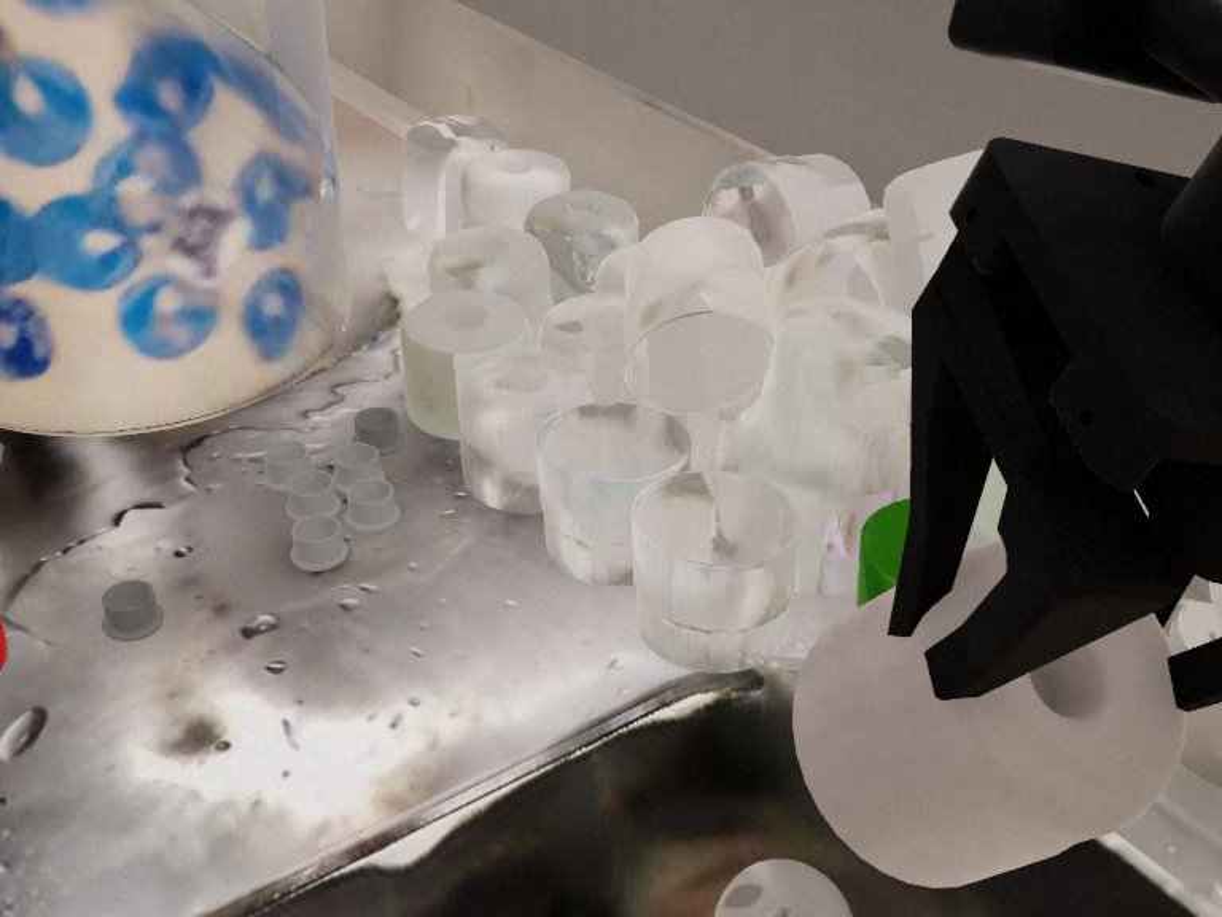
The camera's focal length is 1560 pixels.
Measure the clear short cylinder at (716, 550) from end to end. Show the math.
Actual size ≈ 7.8 cm
Edge pixels: (716, 470), (716, 673)
Size in pixels = 673 − 470 = 203 px
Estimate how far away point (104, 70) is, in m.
0.603
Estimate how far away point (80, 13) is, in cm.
58.8
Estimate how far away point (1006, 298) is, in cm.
24.9
